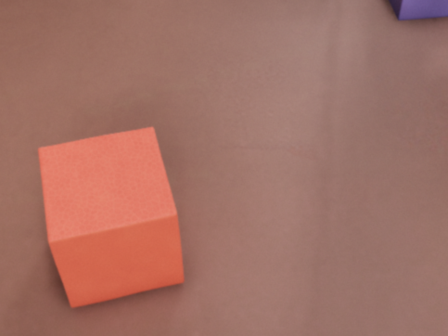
[request] For the orange block at pixel (127, 183), is its width over 5 inches? Yes or no?
[reply] no
